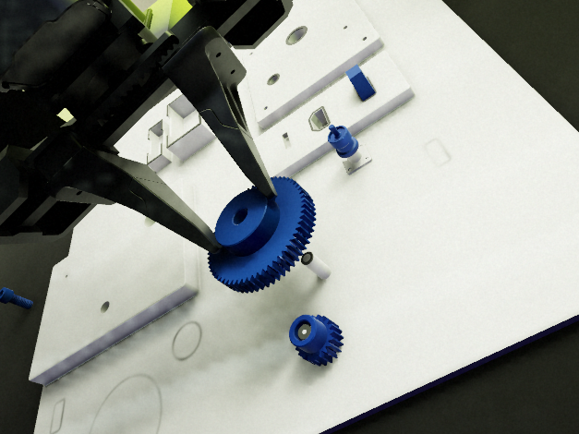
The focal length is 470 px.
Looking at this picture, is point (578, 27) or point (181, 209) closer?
point (181, 209)

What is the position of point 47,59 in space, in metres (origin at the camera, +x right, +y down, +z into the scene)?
(-0.096, -0.063, 0.188)

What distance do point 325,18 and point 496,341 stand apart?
11.48 inches

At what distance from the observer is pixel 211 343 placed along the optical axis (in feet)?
0.918

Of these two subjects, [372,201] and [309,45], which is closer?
[372,201]

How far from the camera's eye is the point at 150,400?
285mm

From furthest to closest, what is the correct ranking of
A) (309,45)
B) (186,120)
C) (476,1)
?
1. (186,120)
2. (309,45)
3. (476,1)

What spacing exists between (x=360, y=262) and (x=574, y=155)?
11.3 cm

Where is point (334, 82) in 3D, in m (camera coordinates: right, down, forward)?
(0.034, -0.100, 0.342)

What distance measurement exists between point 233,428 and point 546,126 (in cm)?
21.7

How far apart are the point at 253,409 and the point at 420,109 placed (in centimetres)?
19.3

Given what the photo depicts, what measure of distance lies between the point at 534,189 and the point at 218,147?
25.2 cm

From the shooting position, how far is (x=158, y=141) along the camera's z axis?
45.6cm

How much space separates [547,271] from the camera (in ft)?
0.624

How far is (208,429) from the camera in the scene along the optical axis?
0.250m

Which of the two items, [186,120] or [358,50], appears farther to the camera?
[186,120]

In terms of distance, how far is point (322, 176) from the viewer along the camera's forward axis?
0.298 m

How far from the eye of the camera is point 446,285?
0.698 ft

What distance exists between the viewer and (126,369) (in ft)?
1.024

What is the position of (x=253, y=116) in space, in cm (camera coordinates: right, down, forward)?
(-2.9, -8.3, 38.2)

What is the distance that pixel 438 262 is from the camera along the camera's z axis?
0.725 ft

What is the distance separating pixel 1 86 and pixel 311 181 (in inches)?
7.03

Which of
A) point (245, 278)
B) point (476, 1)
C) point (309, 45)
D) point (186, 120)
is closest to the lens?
point (245, 278)
